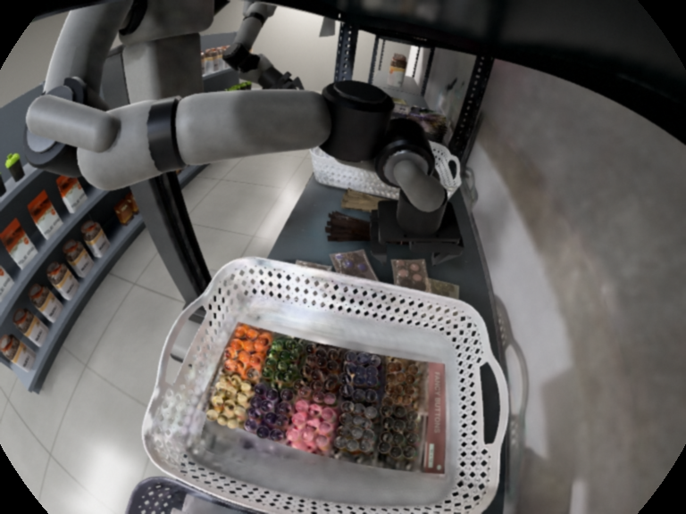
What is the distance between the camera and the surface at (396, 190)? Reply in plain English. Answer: The camera sees the surface at (396, 190) at a depth of 54.3 cm.
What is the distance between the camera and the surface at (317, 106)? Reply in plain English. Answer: The camera sees the surface at (317, 106) at a depth of 18.8 cm.
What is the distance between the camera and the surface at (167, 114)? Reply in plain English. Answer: The camera sees the surface at (167, 114) at a depth of 14.8 cm.
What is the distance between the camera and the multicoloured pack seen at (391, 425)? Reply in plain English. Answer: The camera sees the multicoloured pack seen at (391, 425) at a depth of 25.2 cm.
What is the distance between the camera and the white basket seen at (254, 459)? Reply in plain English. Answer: The camera sees the white basket seen at (254, 459) at a depth of 21.5 cm.
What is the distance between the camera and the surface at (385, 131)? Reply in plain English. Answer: The camera sees the surface at (385, 131) at a depth of 21.7 cm.
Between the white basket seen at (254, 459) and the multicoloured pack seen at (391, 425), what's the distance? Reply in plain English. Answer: The distance separating the white basket seen at (254, 459) and the multicoloured pack seen at (391, 425) is roughly 15.3 cm.
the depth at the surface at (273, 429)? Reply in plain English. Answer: The surface at (273, 429) is at a depth of 23.7 cm.
